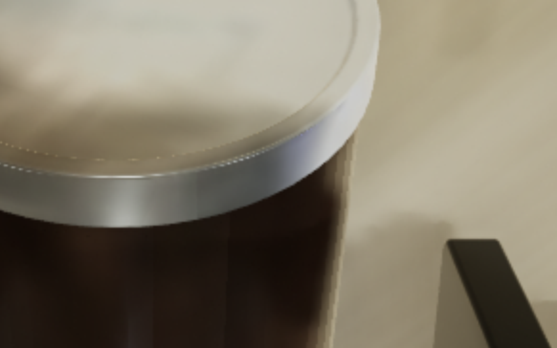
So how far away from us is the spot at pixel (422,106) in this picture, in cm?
19.8
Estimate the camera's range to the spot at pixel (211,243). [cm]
13.8
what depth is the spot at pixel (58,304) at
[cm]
14.2
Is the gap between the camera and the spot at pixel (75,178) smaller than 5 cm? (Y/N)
N.
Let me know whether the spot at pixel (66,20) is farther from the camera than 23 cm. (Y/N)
N.
